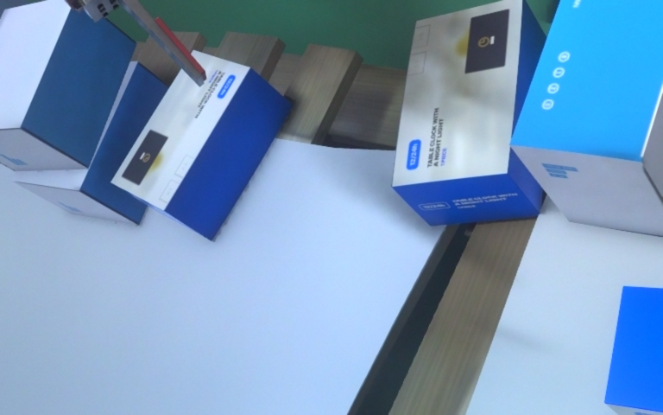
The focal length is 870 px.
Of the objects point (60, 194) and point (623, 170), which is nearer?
point (623, 170)

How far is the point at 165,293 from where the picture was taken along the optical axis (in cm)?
87.1

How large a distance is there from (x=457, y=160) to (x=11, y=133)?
44.5 centimetres

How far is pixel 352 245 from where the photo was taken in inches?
30.17

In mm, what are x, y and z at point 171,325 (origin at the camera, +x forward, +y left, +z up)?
(847, 157, -115)

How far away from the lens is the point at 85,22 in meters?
0.87

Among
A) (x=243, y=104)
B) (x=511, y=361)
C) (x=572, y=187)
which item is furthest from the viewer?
(x=243, y=104)

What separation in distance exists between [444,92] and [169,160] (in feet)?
0.96

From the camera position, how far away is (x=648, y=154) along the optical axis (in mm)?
518

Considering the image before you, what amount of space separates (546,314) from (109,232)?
521 mm

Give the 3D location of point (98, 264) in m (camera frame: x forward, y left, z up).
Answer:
(0.946, 0.254, -0.062)

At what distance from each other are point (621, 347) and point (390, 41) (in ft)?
1.86

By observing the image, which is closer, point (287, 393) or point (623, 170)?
point (623, 170)

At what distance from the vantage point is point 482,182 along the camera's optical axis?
2.111 ft

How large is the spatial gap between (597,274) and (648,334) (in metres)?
0.14

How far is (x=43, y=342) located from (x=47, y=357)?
2.1cm

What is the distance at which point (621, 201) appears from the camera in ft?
1.91

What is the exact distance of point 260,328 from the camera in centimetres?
78.4

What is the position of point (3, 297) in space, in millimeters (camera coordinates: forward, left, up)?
(1012, 383, -106)

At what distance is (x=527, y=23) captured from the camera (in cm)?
69.4

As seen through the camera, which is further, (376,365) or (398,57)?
(398,57)

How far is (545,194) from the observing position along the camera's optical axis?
2.254 feet

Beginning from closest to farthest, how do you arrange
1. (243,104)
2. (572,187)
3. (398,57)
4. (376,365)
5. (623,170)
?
(623,170), (572,187), (376,365), (243,104), (398,57)
